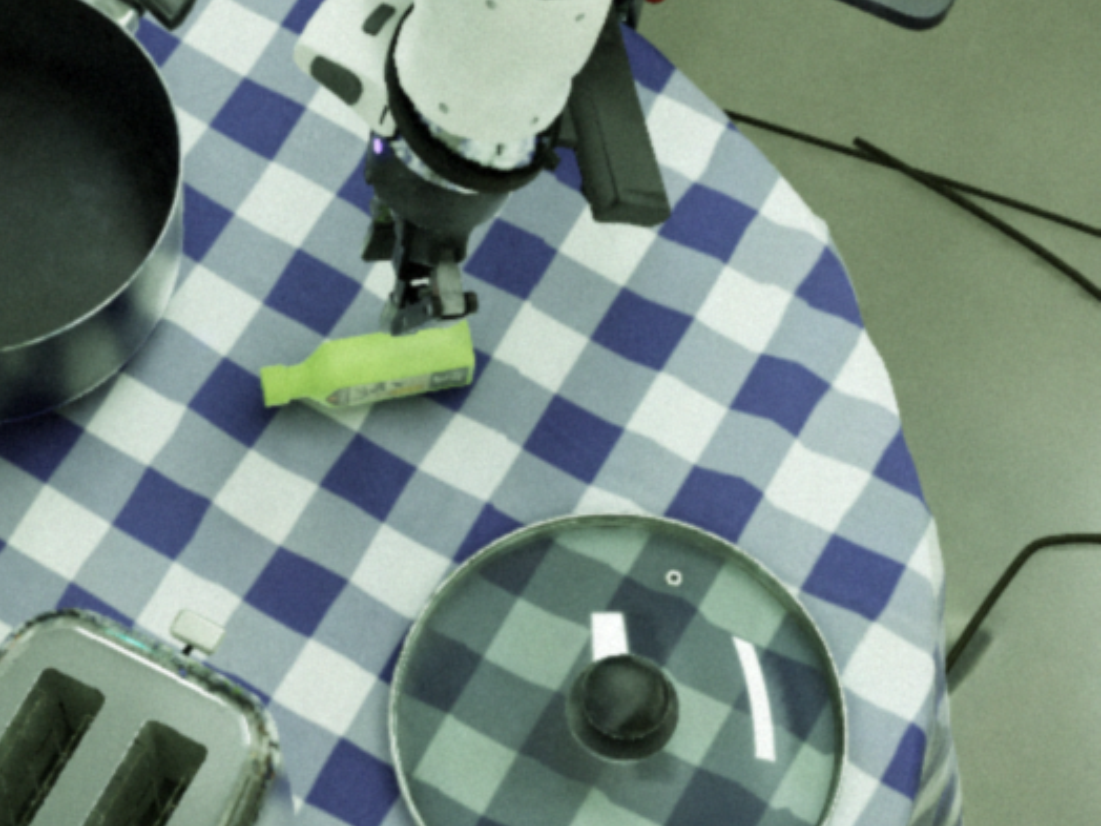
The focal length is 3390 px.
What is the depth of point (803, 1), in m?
2.920
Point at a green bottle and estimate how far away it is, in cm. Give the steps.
Location: (356, 375)
Opposite edges: (260, 386), (472, 351)
Apparent size = √((472 − 260)² + (386 − 351)²) = 215 px
True size ≈ 11.9 cm
Distance = focal length × true size / apparent size = 3390 × 11.9 / 215 = 187.6 cm
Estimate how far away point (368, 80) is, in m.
1.637
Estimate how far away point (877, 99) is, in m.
2.881
